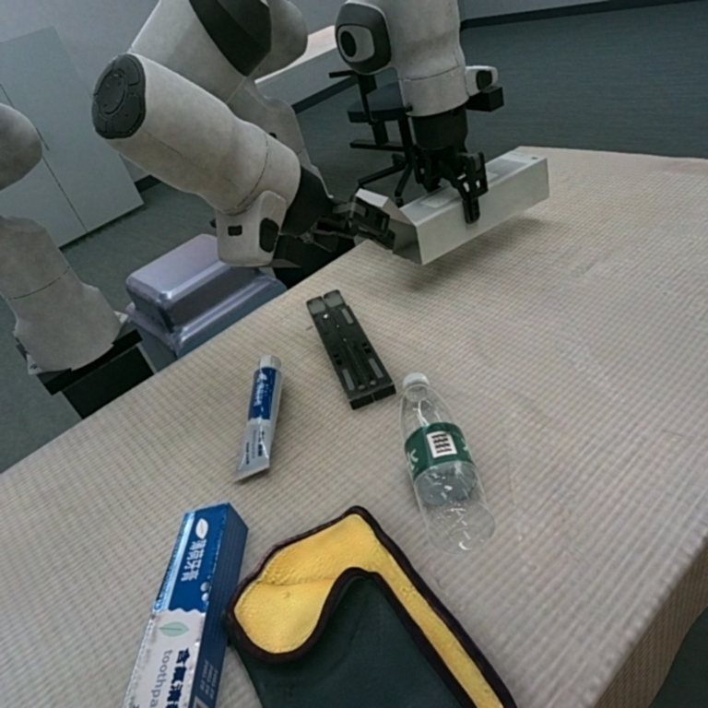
**Question:** Which is farther from the spot the photo was taken from, the spot at pixel (x=591, y=422) or the black folding stand seen at (x=351, y=359)? Use a full sentence.
**Answer:** Between the spot at pixel (x=591, y=422) and the black folding stand seen at (x=351, y=359), the one lying at greater depth is the black folding stand seen at (x=351, y=359).

**Question:** Camera-to-spot at pixel (x=43, y=548) range? Use a full sentence.
**Answer:** In this image, the depth of the spot at pixel (x=43, y=548) is roughly 66.0 centimetres.

**Question:** Check whether the spot at pixel (x=382, y=233) lies at a greater depth than the spot at pixel (x=345, y=581). Answer yes or no.
**Answer:** yes

